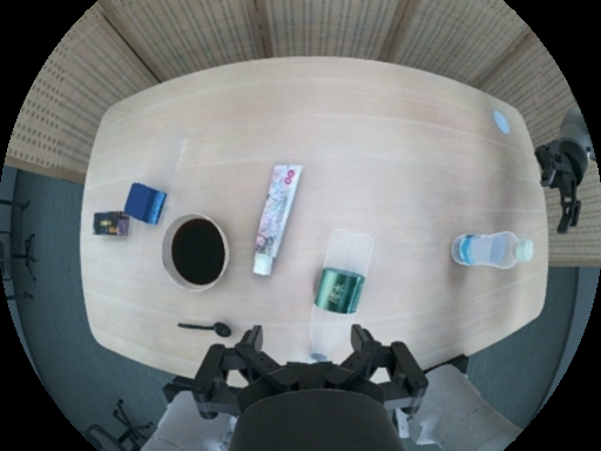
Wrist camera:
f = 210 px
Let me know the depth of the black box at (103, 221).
31.1 cm.
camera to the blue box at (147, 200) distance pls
29.5 cm.
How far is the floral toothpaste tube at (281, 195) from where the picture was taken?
32.1 cm.
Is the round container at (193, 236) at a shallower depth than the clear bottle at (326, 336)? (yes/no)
No.
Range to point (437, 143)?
34.3 cm.
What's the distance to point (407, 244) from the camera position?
32.9 cm.
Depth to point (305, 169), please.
34.2 cm.
